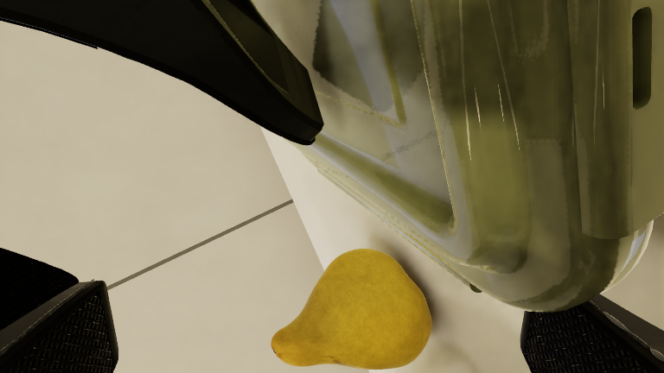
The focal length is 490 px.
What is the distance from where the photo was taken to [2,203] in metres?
0.482

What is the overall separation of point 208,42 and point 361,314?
0.219 m

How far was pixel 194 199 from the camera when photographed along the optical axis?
1.760 ft

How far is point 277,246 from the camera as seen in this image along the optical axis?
1.857 feet

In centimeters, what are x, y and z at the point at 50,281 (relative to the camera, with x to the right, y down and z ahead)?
(-8.8, 3.0, 15.4)

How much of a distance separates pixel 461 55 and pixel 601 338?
0.063m

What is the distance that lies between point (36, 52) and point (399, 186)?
0.511m

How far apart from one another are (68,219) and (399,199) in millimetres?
493

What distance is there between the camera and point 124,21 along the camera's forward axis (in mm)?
67

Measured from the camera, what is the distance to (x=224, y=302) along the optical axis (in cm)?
55.1

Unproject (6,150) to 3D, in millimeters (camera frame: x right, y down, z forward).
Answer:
(-318, -35, 482)

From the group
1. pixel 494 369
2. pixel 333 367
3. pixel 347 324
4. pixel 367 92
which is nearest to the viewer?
pixel 367 92

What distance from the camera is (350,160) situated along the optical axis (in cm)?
11.7

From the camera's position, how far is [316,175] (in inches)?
16.12

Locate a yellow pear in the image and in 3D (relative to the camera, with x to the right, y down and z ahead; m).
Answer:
(335, 325), at (0.002, 0.077, 0.272)

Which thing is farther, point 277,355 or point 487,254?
point 277,355

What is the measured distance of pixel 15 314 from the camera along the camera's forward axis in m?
0.140

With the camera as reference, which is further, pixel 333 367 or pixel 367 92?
pixel 333 367
